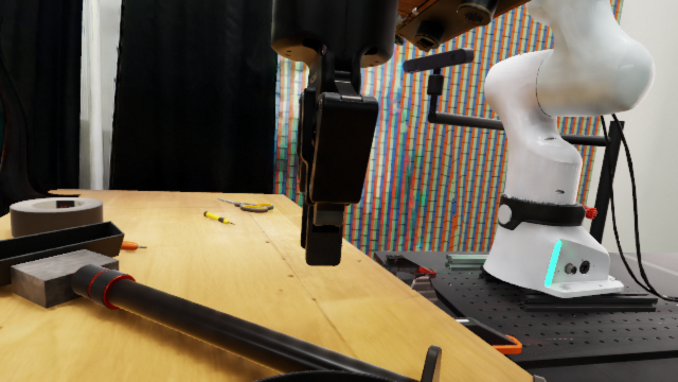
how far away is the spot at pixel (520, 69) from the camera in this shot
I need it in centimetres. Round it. The camera is separated from the spot at pixel (520, 69) by 62 centimeters.
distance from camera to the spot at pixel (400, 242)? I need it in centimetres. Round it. Judging by eye, the spot at pixel (400, 242) is 160 centimeters from the camera.
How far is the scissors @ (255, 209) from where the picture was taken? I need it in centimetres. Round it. The depth of the scissors @ (255, 209) is 87 centimeters.
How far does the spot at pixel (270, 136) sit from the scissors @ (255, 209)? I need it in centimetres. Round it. The estimated distance from the spot at pixel (270, 136) to the scissors @ (255, 209) is 50 centimeters.
